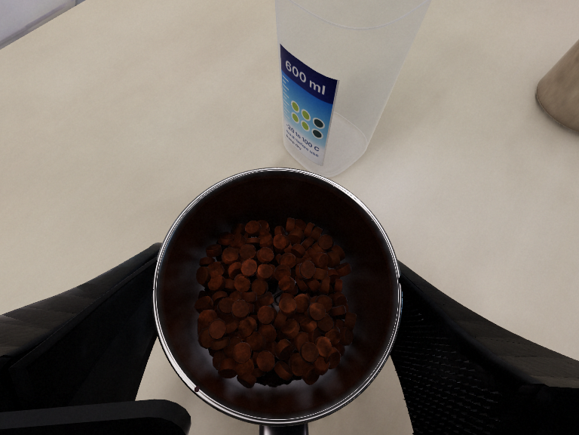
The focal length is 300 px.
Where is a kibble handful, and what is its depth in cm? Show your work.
Pixel: (221, 322)
Edges: (197, 339), (275, 339)
Apparent size = 275 - 197 = 78 px
Physical size ≈ 3.1 cm
Depth = focal length * physical size / apparent size = 300 * 3.1 / 78 = 11.9 cm
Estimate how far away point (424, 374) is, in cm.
8.3
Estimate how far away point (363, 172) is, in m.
0.242
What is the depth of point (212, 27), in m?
0.330
